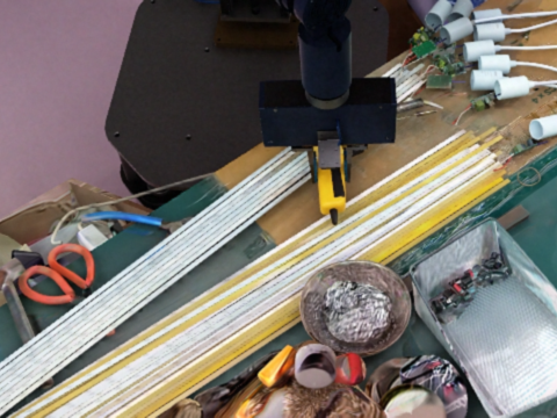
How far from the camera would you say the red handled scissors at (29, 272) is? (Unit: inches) 48.0
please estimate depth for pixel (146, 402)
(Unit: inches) 43.7
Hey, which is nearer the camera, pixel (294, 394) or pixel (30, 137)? pixel (294, 394)
